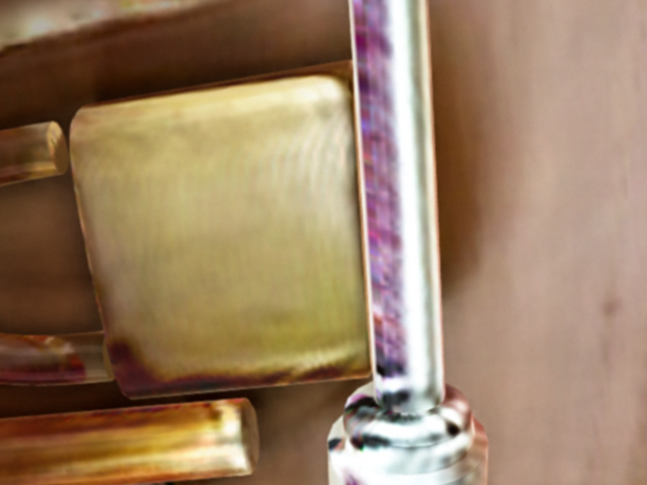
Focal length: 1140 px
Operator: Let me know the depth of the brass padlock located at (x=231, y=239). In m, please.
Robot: 0.12 m
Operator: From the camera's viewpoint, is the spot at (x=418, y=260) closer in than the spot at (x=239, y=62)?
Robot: yes
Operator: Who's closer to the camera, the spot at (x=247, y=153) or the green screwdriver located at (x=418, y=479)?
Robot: the green screwdriver located at (x=418, y=479)
